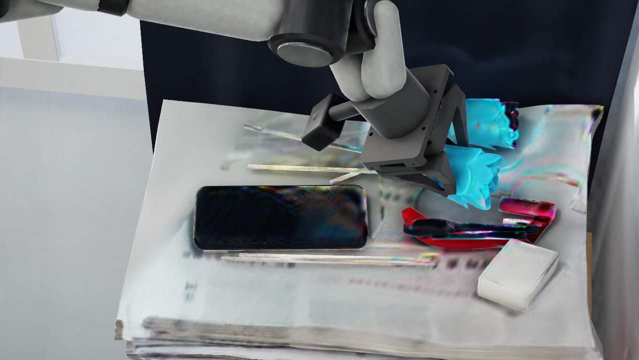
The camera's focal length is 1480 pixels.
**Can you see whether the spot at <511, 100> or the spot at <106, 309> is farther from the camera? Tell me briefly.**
The spot at <106, 309>, I'd say.

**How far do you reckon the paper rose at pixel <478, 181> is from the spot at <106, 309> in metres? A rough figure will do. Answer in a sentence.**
It's about 0.8m.

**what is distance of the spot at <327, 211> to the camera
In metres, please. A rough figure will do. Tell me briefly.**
About 1.4m from the camera.

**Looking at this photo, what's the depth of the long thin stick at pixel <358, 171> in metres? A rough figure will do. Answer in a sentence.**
Its depth is about 1.4m.

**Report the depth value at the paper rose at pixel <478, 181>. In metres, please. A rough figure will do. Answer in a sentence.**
Its depth is about 1.3m.

